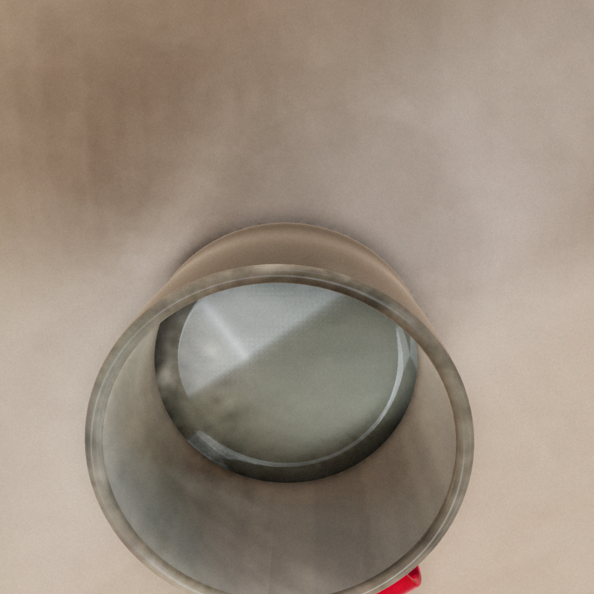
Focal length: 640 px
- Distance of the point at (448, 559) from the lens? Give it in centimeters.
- Somewhere near 15.0 centimeters.
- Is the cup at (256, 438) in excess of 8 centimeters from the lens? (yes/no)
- yes
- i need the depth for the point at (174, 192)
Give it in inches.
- About 5.0 inches from the camera.
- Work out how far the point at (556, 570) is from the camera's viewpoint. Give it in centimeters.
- That's 15.1 centimeters.
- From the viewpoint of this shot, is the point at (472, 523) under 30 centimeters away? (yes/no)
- yes
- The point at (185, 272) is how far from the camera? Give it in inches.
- Its depth is about 3.9 inches.
